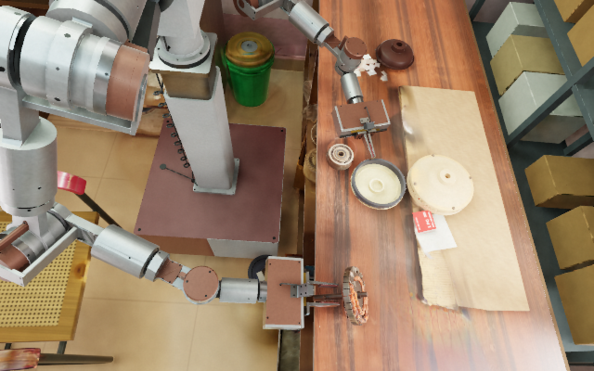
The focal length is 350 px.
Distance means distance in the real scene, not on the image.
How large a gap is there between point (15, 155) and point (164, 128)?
117.4 cm

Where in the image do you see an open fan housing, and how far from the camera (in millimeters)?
(376, 175), 1023 millimeters

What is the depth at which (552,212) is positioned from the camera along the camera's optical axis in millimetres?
1370

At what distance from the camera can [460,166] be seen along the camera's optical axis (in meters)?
1.004

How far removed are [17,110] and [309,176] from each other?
103.1 centimetres

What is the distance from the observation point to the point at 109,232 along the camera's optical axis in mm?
680

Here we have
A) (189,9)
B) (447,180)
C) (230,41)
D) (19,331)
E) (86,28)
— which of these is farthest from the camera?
(230,41)

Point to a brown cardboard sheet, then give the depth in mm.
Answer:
(430, 130), 1118 mm

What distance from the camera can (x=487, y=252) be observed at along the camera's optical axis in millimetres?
940

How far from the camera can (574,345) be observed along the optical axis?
114.5 centimetres

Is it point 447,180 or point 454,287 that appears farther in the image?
point 447,180

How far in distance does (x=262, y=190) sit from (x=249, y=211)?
11.3 centimetres

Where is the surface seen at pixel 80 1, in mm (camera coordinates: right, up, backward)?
(-269, 229, -429)

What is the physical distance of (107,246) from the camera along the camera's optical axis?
668 mm

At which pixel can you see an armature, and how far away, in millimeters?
[356, 294], 772 millimeters

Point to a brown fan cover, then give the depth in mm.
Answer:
(402,55), 1216 mm

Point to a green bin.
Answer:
(256, 82)

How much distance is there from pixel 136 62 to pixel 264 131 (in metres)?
1.218

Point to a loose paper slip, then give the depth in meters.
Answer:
(439,240), 0.937 meters

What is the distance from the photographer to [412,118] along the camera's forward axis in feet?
3.721

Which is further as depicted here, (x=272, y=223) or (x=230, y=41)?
(x=230, y=41)

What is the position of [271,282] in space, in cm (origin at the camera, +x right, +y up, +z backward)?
(-5.6, -21.5, -76.5)

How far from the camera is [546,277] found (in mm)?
1244
